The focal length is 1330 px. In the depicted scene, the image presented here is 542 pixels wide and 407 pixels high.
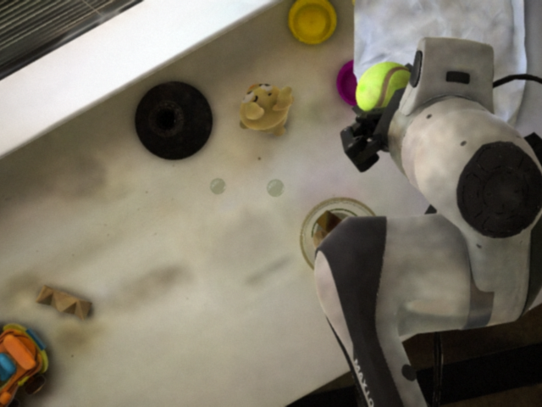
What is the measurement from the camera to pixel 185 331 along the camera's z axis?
5.427 ft

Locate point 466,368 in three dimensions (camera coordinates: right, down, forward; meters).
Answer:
(0.356, 0.301, 2.429)

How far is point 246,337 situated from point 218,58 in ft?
1.136

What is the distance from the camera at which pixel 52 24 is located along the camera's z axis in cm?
114.1

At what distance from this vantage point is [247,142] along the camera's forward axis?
164.7 cm

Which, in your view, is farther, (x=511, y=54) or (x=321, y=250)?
(x=511, y=54)

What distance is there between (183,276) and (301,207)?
0.170 m

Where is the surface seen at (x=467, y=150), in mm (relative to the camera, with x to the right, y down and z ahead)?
(148, -40, 998)

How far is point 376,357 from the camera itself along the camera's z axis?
1.016 metres

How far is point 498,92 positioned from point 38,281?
0.621 meters

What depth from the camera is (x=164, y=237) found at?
165.2 cm

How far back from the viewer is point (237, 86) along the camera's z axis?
1.646 meters

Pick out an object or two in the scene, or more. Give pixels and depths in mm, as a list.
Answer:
- black candlestick holder [179, 132]: 1626 mm
- yellow cup [317, 17]: 1639 mm
- yellow toy bunny [255, 114]: 1527 mm

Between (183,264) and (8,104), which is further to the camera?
(183,264)

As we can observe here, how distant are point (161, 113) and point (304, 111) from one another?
0.187 metres

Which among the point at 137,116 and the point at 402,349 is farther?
the point at 137,116

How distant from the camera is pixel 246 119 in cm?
155.9

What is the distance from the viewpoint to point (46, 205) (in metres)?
1.653
